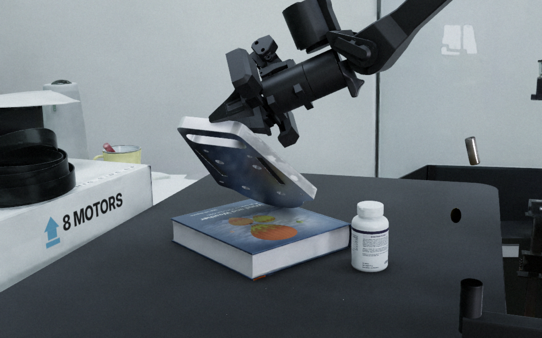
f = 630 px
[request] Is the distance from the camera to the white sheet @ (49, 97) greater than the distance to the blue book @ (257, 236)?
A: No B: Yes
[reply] B
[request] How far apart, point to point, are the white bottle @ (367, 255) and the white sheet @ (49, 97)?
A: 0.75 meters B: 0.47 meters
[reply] A
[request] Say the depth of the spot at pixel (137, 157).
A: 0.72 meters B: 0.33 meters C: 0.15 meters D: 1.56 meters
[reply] D
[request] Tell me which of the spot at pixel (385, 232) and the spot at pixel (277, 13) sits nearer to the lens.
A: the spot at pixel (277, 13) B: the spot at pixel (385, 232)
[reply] B
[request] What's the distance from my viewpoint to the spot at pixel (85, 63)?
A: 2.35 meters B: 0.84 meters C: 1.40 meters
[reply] A
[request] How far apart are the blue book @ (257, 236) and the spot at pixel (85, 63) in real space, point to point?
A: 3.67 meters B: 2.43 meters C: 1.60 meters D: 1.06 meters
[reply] C
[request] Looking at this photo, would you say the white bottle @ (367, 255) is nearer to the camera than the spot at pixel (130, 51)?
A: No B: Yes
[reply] B
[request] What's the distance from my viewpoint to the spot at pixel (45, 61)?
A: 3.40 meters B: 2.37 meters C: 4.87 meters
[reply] B
